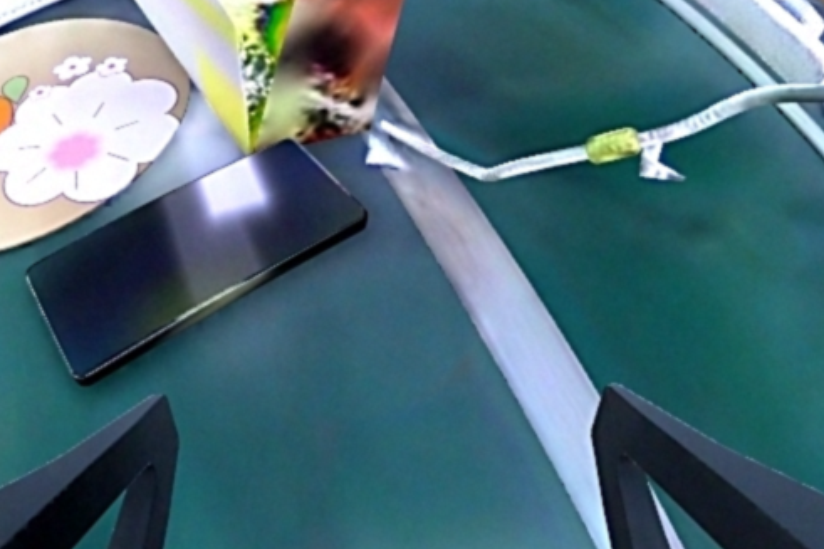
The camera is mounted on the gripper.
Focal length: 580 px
**Question:** Which direction, left or right, aligns the end effector with the black phone located at (281, 197)?
**Answer:** Left.

**Question:** The black phone located at (281, 197) — depth? Use centimetres.
**Answer:** ~27.7 centimeters.

**Question:** Is the target, the point at (297, 467), left or right of where the fingers are?
**Answer:** Left.

**Question:** Are the gripper and the point at (477, 291) aligned to within 4.8 centimeters? (Y/N)
**Answer:** N.

